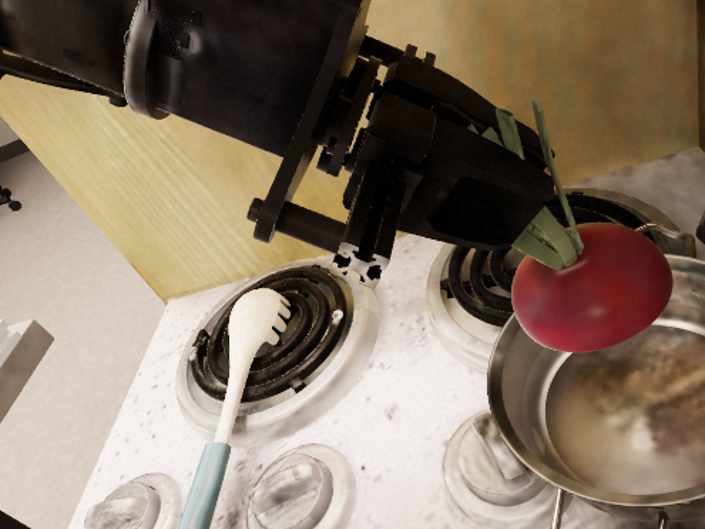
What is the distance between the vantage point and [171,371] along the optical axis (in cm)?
36.2

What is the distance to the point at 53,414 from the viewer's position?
4.698 feet

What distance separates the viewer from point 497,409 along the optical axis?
8.04 inches

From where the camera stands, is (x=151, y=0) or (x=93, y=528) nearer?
(x=151, y=0)

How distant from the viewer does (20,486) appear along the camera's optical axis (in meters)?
1.276

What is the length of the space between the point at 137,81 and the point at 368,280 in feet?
0.238

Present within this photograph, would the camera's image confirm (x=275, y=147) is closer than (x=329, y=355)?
Yes

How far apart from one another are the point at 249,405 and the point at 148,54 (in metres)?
0.218

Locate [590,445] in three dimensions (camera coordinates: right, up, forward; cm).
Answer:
(9.0, -6.8, 20.6)

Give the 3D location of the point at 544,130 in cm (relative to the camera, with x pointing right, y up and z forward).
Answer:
(4.7, 3.3, 13.0)

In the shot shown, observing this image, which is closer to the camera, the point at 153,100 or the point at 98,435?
the point at 153,100

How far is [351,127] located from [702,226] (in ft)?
0.471

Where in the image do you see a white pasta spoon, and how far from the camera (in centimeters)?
(194, 518), 24.2 centimeters

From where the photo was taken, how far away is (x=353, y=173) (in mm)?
132

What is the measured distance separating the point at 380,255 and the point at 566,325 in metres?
0.079

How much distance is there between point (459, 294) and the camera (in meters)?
0.282

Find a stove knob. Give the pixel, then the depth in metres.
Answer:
(110,516), 0.266 metres

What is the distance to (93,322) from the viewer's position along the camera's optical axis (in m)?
1.699

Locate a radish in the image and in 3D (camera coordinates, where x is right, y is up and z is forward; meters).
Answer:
(574, 295), at (0.065, -0.009, 0.158)

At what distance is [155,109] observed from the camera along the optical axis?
0.457 feet
